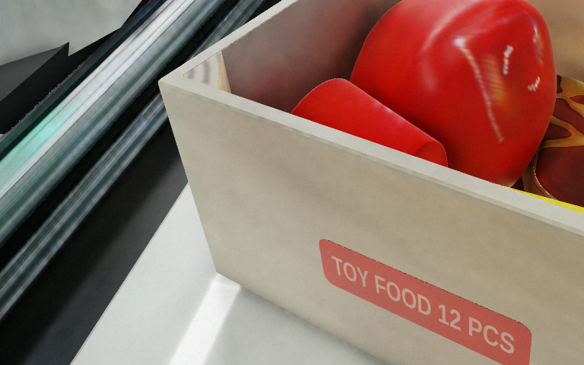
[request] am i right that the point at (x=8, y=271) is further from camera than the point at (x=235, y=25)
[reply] no
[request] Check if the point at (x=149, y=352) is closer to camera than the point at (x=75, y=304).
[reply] yes
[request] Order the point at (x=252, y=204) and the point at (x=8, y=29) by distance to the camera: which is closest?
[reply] the point at (x=252, y=204)
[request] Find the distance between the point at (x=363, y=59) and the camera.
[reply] 19.6 centimetres
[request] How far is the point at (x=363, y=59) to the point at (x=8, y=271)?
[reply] 14.4 centimetres
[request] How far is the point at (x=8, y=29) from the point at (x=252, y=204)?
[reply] 17.7 centimetres
